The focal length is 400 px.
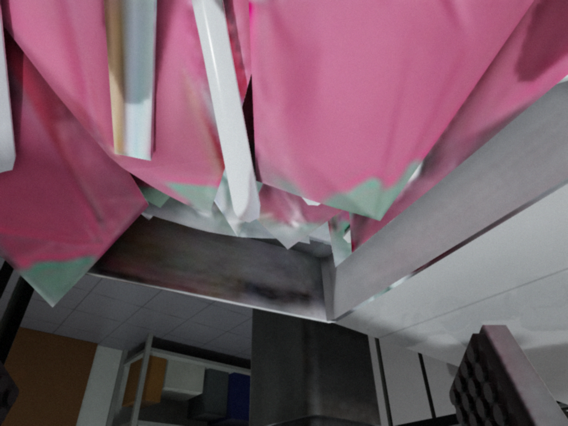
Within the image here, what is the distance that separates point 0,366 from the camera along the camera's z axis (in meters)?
0.082

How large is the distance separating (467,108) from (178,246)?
0.137 metres

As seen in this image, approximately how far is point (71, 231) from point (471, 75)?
5.57 inches

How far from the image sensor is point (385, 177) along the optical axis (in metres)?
0.135

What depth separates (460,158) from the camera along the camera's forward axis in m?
0.135

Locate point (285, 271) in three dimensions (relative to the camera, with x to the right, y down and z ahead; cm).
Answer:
(0.1, 3.2, 21.6)

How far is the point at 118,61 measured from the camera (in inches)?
3.98

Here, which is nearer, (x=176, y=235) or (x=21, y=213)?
(x=21, y=213)

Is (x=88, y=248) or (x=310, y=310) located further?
(x=310, y=310)

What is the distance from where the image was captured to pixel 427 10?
0.300 feet

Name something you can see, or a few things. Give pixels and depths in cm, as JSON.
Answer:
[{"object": "narrow wrapped strip", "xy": [129, 36], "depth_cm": 9.6}, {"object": "white spoon", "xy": [222, 104], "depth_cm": 10.6}]

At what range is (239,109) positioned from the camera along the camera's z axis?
0.355ft

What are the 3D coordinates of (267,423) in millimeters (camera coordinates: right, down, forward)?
(-22, 281, 536)

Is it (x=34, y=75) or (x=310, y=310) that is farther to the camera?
(x=310, y=310)

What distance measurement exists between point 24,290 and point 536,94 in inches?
33.70

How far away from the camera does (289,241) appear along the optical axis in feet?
0.613

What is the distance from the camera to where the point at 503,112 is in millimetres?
121

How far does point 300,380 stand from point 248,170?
459 millimetres
